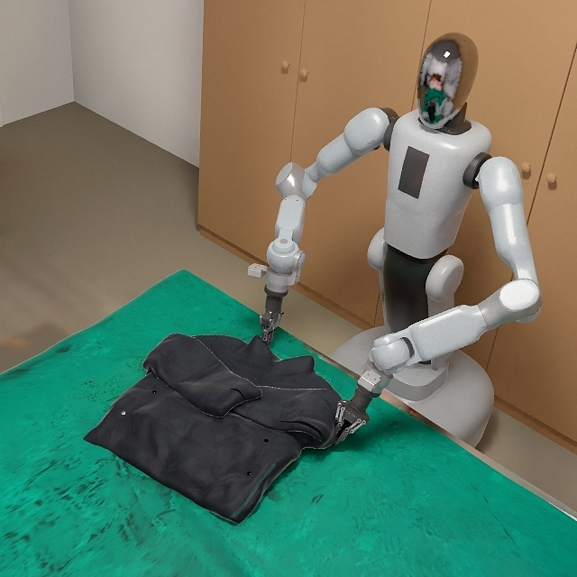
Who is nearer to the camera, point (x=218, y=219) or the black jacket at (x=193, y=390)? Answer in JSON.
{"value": "black jacket at (x=193, y=390)"}

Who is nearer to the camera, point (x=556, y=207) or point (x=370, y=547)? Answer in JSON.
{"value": "point (x=370, y=547)"}

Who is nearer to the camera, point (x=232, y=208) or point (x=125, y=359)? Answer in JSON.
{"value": "point (x=125, y=359)"}

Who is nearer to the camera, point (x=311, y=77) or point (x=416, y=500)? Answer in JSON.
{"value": "point (x=416, y=500)"}

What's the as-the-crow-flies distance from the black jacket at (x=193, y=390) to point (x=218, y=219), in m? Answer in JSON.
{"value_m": 1.63}

